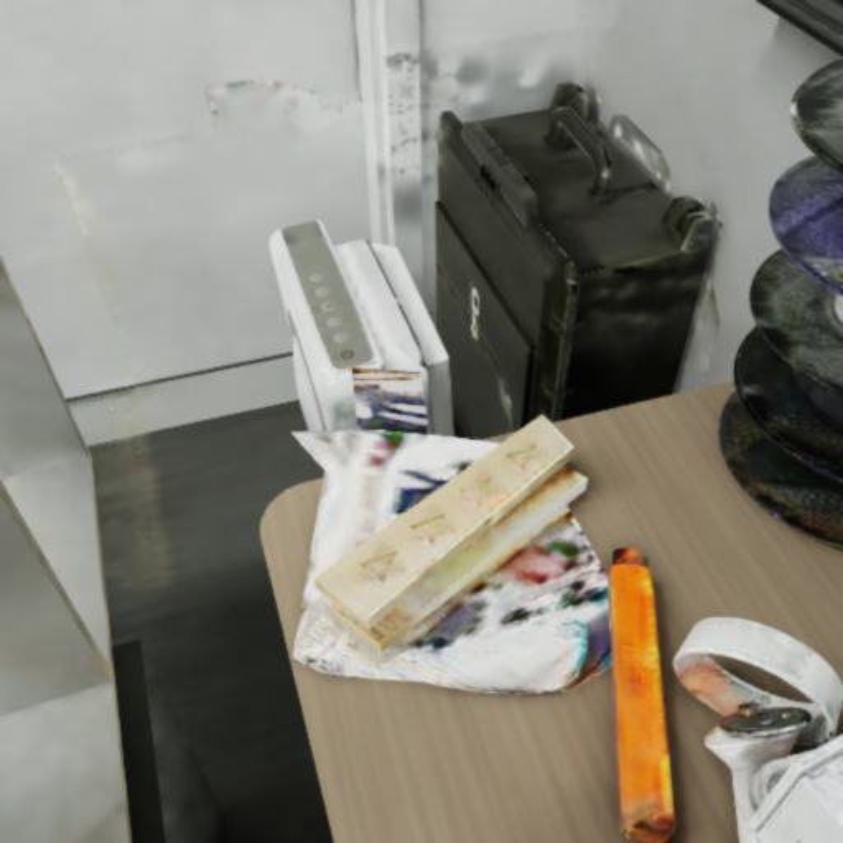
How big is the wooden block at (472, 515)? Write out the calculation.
True size ≈ 20.6 cm
Opposite edges: (339, 622), (567, 440)
Size in the image = √((567 − 339)² + (622 − 440)²) = 292 px
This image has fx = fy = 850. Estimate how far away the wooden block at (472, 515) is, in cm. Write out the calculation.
Distance = focal length × true size ÷ size in the image = 850 × 20.6 ÷ 292 = 60.0 cm
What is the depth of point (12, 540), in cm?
62.8
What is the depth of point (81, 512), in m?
0.93
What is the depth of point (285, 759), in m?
1.23
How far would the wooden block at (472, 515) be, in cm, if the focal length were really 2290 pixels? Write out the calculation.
Distance = focal length × true size ÷ size in the image = 2290 × 20.6 ÷ 292 = 161.6 cm
